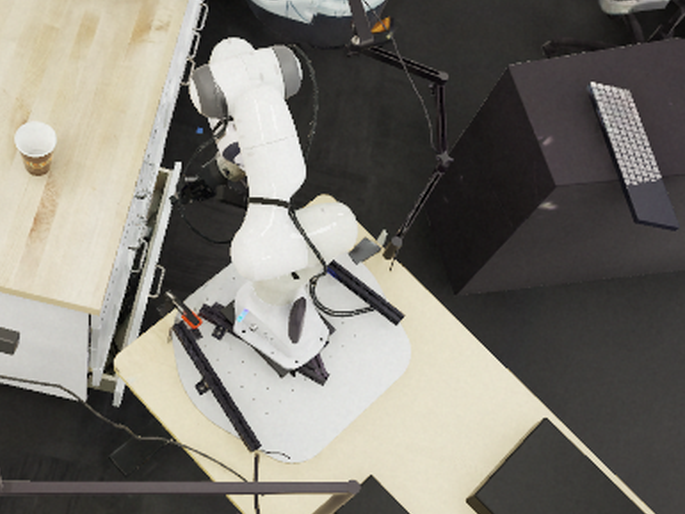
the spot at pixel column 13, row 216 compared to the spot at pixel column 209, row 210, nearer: The spot at pixel column 13, row 216.
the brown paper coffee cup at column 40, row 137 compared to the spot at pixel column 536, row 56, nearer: The brown paper coffee cup at column 40, row 137.
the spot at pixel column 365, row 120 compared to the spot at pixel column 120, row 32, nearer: The spot at pixel column 120, row 32.
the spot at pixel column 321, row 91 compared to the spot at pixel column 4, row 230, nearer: The spot at pixel column 4, row 230.
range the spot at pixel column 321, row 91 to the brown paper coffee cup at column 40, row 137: 1.56 meters.
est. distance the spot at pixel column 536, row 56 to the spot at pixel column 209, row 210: 1.50 meters.
